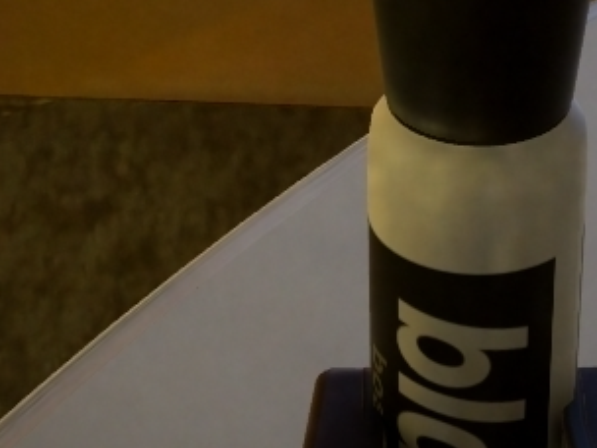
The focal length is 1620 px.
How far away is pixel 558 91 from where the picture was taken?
12.1 cm

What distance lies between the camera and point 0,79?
158.8 centimetres

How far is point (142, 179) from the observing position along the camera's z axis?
1.496m

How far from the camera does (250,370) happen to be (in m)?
0.272

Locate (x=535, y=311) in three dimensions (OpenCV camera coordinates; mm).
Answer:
(19, 7, 129)

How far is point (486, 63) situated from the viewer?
0.117 m

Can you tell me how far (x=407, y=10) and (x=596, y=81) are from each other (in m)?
0.231

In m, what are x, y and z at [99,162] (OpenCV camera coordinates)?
(-0.184, -0.058, 1.517)

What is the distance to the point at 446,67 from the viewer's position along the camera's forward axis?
118 mm

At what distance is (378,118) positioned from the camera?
12.8cm

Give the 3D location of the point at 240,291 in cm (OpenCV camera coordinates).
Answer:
(-1.0, 1.2, 28.7)

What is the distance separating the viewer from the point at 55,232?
4.710 feet

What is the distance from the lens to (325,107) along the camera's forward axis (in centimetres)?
158.8
